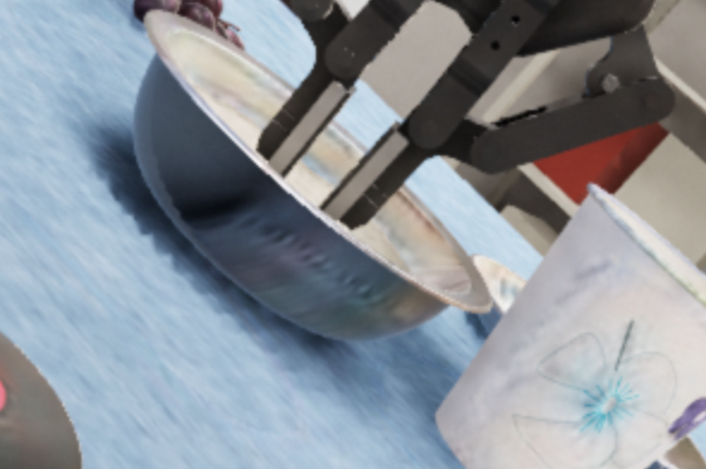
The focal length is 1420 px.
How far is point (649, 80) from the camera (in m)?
0.40
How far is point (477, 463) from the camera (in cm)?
41.3
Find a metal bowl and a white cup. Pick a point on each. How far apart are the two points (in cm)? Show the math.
Metal bowl: at (254, 226), depth ≈ 37.7 cm
White cup: at (597, 348), depth ≈ 40.0 cm
Offset in the image plane ≈ 10.2 cm
Depth offset = 40.0 − 37.7 = 2.3 cm
Total distance = √(offset in the image plane² + depth offset²) = √(10.2² + 2.3²) = 10.5 cm
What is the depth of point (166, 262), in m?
0.38
